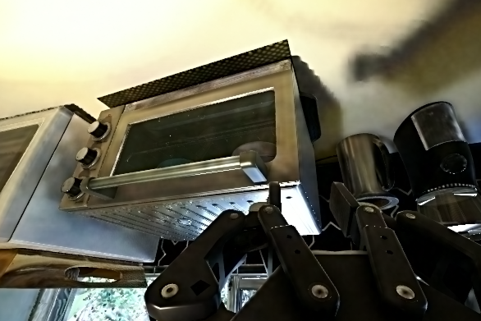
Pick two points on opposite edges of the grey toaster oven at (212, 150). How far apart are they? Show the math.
Actual size ≈ 42.4 cm
Edges: (75, 157), (312, 146)
Size in the image = √((312 - 75)² + (157 - 146)²) = 237 px
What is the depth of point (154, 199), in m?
0.330
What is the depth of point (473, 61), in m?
0.406
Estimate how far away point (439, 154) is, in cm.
45.6
